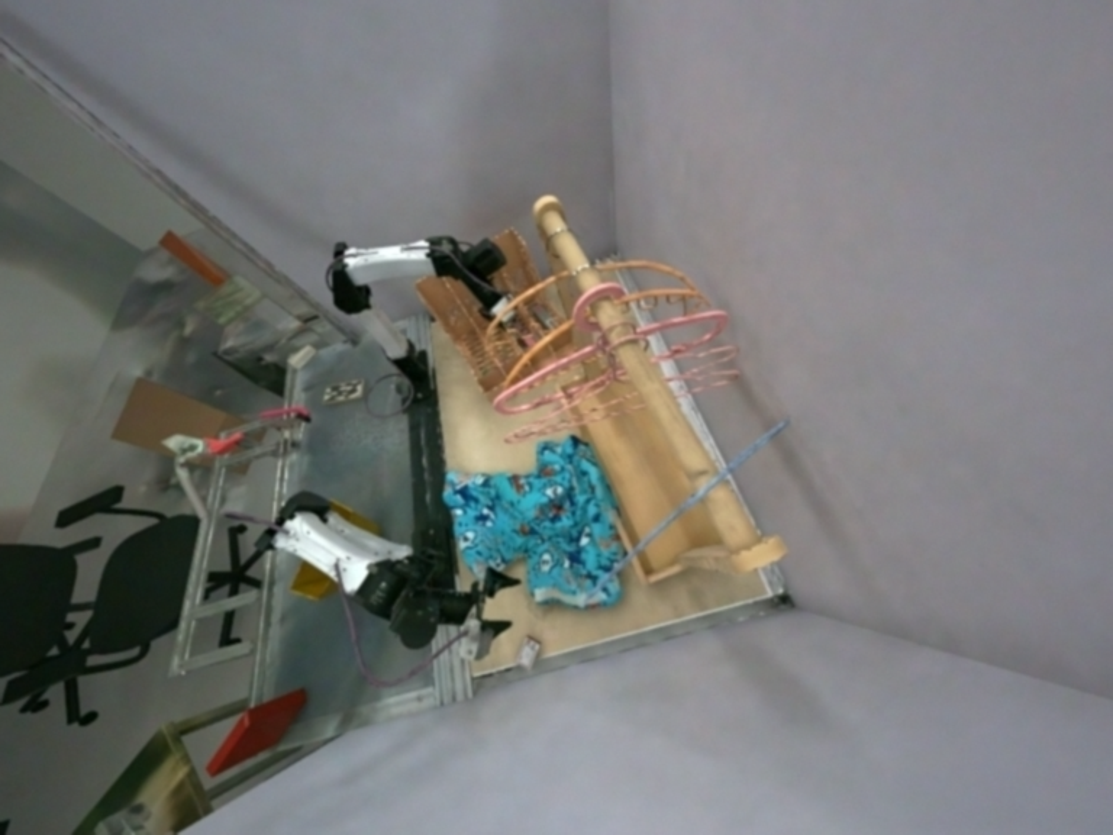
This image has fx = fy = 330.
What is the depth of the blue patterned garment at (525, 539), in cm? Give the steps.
True size ~ 40.4 cm
Edge pixels: (464, 560), (618, 509)
Size in pixels = sqrt((618 - 464)**2 + (560 - 509)**2) = 162 px
Distance from the camera = focal length * true size / size in pixels = 330 * 40.4 / 162 = 82.3 cm
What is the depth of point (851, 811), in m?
0.226
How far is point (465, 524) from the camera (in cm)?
87.6
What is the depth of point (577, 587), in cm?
76.9
